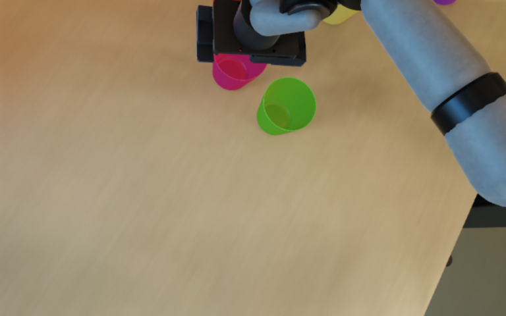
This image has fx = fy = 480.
Can the hand, opened 20 centimeters, get around the green plastic cup at (290, 98)? Reply YES or NO.
YES
Depth to the green plastic cup at (290, 98), please. [centimetres] No need to be exact.
72 centimeters
